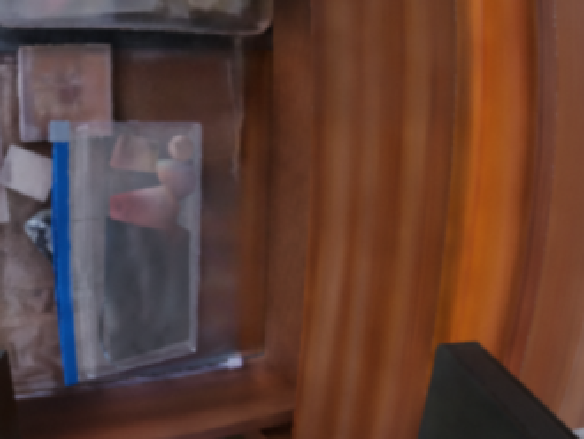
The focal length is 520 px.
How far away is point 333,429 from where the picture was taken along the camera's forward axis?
0.31 meters

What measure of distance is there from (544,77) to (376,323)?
0.15 metres

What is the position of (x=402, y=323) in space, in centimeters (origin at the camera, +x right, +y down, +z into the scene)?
(5.6, 5.1, 25.2)

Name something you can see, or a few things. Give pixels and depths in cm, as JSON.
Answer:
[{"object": "clear zippered pouch", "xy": [99, 223], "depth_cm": 34.3}]

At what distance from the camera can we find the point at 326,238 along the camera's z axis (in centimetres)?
30.7

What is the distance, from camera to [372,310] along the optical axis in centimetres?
27.3

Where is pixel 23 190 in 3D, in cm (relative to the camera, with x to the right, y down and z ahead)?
(-19.1, -2.1, 33.6)

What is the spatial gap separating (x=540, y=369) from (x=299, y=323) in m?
0.26

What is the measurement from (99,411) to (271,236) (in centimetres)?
20.5

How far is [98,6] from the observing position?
0.992 ft

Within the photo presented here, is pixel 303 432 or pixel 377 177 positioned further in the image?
pixel 303 432

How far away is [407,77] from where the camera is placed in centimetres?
23.6

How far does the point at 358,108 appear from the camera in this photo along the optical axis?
271 mm

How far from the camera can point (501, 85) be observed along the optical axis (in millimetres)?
170

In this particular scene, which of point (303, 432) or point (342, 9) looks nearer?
point (342, 9)

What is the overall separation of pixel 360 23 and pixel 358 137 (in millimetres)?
60

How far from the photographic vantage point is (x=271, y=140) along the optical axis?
1.439ft

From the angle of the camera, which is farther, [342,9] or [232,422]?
[232,422]
